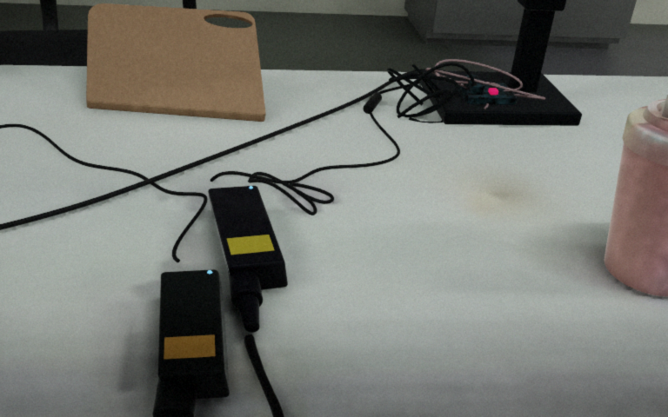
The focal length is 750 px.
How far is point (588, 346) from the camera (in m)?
0.54
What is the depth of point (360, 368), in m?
0.50
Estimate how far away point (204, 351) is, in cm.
46.4
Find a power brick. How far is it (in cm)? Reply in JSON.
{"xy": [195, 349], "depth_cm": 46.5}
